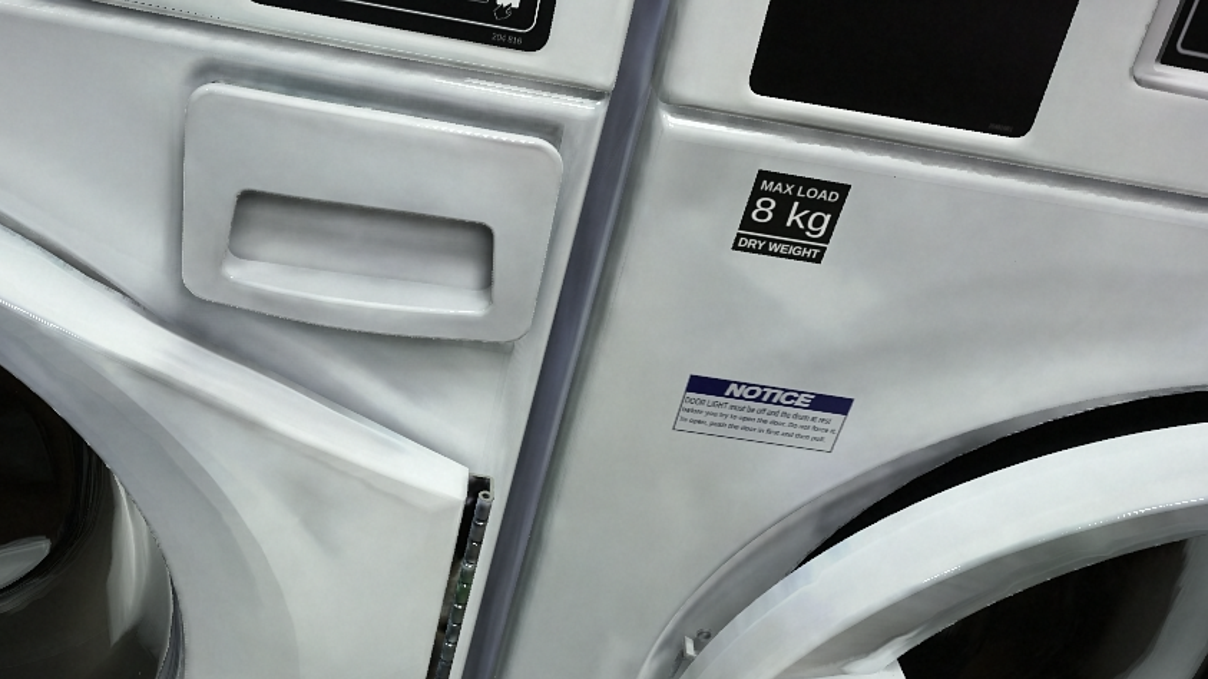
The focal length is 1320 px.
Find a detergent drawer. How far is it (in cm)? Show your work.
Position in the image: (361, 245)
Edge pixels: (183, 189), (545, 251)
Apparent size = sqrt((545 - 183)**2 + (251 - 189)**2) = 367 px
True size ~ 13.8 cm
Distance = focal length * true size / apparent size = 1320 * 13.8 / 367 = 49.6 cm
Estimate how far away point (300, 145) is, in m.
0.478
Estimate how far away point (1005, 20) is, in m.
0.468
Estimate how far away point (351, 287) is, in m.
0.522
